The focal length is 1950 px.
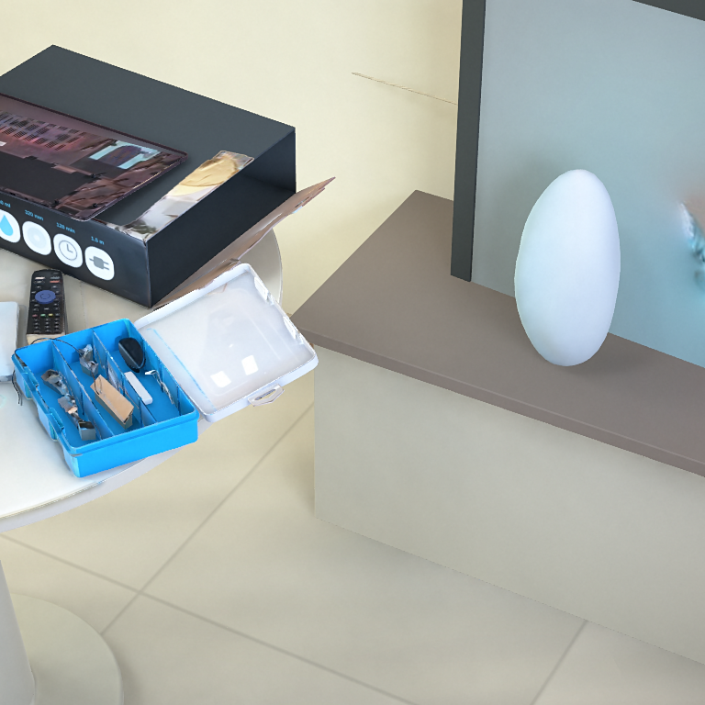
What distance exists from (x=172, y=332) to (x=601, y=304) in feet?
2.634

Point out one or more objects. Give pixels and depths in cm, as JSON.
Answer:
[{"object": "tan rectangular block", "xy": [105, 397], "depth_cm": 240.2}, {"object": "black oval disc", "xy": [135, 361], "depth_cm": 246.5}, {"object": "laptop bottom cover", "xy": [76, 183], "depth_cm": 259.8}]

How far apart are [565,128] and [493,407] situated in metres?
0.463

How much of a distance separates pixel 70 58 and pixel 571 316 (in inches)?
33.74

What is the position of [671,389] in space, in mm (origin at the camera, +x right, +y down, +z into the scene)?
(509, 59, 3115)

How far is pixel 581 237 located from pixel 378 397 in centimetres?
51.6

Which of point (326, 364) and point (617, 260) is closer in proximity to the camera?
point (617, 260)

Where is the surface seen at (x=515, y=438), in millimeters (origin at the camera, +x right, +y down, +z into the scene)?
(265, 140, 3178)

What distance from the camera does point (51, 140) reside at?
2700 mm

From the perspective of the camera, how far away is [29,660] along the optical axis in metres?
3.186

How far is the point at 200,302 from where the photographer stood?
2527 millimetres

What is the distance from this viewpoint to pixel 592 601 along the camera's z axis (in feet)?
10.796

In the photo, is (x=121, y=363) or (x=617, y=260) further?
(x=617, y=260)

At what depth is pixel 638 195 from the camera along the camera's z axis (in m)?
3.060

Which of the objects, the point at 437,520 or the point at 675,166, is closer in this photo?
the point at 675,166

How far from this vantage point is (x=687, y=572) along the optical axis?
3.149m

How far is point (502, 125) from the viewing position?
3.142 meters

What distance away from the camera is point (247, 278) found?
2.534m
